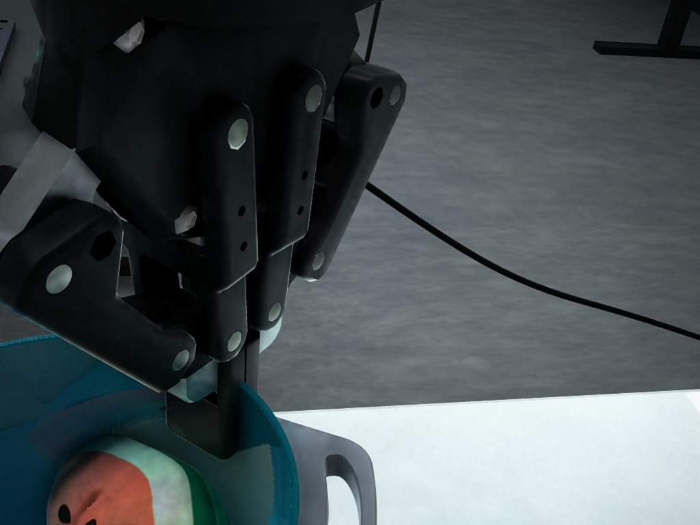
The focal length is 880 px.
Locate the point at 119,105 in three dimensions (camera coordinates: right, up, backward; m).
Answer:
(-0.040, 0.027, -0.151)

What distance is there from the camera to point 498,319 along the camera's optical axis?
1985 mm

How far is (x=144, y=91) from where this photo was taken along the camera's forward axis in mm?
154

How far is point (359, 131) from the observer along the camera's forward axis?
0.22 metres

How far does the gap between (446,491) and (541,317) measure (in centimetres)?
169.5

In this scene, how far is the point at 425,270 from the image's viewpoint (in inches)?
83.29

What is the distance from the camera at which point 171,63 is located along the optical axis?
157 mm

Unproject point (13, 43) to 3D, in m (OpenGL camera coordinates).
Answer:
(-0.398, 0.259, -1.039)

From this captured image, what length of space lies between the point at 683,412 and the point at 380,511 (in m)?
0.17

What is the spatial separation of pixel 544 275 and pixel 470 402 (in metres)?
1.80

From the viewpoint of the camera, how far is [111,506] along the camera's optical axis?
22.9cm

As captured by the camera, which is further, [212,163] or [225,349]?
[225,349]

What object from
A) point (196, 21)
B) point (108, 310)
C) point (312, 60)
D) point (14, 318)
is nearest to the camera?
point (196, 21)

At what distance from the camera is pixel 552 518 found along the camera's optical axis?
0.36 meters

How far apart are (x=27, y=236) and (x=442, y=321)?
5.992ft

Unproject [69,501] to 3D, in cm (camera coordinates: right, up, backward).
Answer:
(-7.6, -6.5, -23.9)

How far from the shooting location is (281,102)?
0.19 metres

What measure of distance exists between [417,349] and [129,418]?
5.331 feet

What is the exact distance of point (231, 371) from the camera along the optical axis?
8.55 inches

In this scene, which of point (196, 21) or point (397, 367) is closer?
point (196, 21)

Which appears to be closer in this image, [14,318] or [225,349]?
[225,349]

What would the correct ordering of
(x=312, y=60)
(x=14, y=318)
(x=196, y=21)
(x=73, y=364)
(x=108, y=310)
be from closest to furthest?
(x=196, y=21)
(x=108, y=310)
(x=312, y=60)
(x=73, y=364)
(x=14, y=318)

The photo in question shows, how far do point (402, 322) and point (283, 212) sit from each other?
5.720 feet
